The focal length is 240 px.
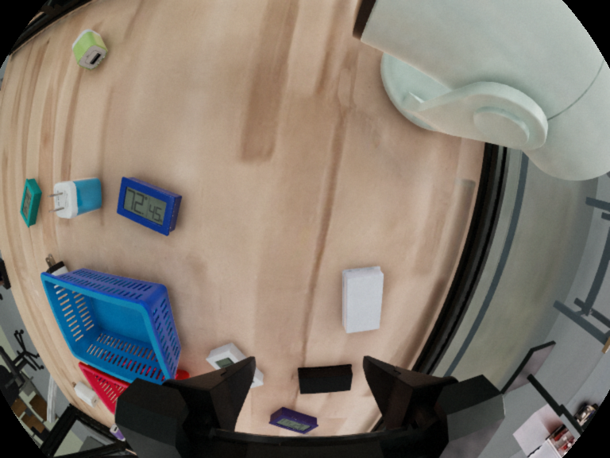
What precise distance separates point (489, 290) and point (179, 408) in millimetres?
1564

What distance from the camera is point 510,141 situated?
2.83 inches

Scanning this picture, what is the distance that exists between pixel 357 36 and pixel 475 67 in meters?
0.052

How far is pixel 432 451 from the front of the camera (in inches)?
2.46

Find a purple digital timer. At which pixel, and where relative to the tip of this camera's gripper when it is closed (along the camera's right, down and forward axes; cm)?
(289, 421), offset (-2.3, 14.6, 7.5)

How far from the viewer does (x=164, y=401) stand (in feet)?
0.233

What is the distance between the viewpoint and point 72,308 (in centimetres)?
16.5

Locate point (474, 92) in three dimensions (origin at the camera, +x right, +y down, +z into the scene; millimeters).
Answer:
(65, -52, 64)

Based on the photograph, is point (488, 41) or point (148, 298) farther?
point (148, 298)

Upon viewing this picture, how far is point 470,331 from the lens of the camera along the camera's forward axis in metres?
1.160

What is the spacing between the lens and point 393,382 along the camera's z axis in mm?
105

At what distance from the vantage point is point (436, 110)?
0.102 metres

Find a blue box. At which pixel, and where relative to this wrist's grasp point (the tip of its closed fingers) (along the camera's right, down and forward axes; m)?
(156, 207), offset (-0.119, -0.115, 0.003)

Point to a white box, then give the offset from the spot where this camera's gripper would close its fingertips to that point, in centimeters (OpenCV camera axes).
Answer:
[367,285], offset (4.6, -5.3, 2.2)

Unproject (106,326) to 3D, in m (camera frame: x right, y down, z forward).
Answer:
(-0.249, 0.122, 0.205)

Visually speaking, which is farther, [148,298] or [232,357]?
[232,357]

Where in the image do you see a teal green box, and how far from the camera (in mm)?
(38,190), 155 mm

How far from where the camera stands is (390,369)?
0.390 ft

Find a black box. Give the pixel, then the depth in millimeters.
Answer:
(332, 378), 208 millimeters

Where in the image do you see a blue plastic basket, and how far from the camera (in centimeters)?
(121, 311), 19.9 centimeters

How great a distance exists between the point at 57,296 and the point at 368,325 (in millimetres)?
322
